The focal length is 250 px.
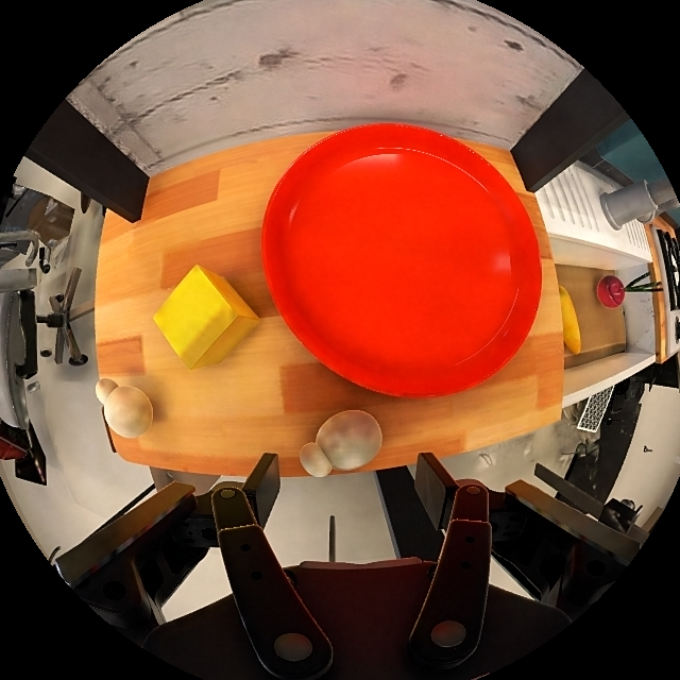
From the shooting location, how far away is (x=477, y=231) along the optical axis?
5.75 inches

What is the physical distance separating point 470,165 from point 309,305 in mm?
158

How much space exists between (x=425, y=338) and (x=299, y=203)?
0.116 meters

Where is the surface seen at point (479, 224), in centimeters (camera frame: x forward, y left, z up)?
(14.6, -9.8, 8.1)

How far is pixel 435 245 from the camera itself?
145 millimetres

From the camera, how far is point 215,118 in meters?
0.110

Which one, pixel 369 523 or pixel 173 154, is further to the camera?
pixel 369 523

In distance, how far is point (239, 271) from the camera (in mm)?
147

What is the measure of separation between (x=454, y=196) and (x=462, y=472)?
85.8 cm

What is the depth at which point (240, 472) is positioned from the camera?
14.8cm

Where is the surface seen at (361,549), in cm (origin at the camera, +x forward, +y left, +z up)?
(70.7, -8.1, -77.8)

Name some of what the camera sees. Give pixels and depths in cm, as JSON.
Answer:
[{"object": "red radish", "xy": [607, 288], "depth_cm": 21.8}, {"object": "red plate", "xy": [373, 298], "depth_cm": 14.5}, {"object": "yellow block", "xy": [197, 315], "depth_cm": 11.0}]

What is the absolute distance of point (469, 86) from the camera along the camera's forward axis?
0.090 meters

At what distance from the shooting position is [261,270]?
0.483ft

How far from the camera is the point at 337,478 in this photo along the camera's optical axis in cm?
70.2

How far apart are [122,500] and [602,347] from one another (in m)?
1.681

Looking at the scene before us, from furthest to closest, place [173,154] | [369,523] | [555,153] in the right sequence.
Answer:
[369,523] → [173,154] → [555,153]
